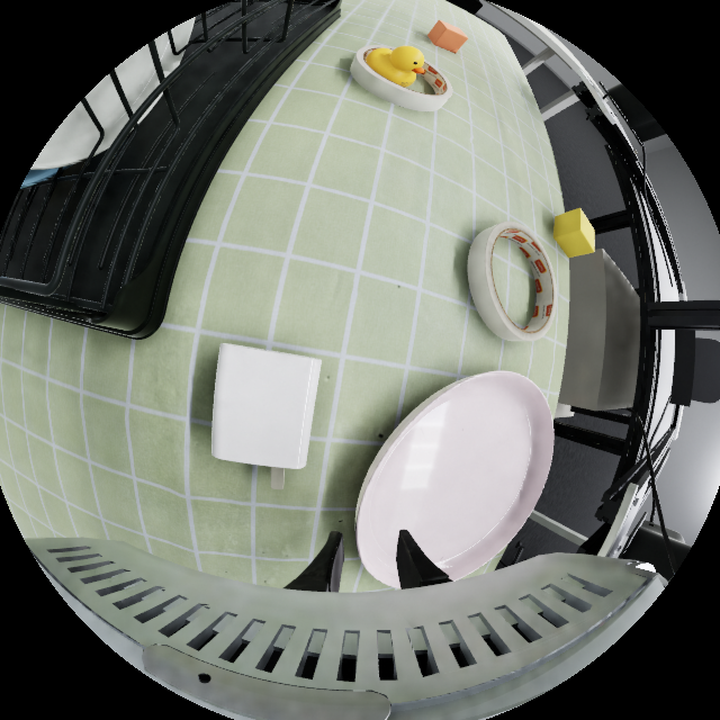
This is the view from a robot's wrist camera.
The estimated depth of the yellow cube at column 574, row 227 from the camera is 0.17 m.
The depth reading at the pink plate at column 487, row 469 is 0.18 m.
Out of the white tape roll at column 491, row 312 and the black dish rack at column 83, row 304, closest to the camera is the black dish rack.
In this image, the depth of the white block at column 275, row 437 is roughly 0.10 m.
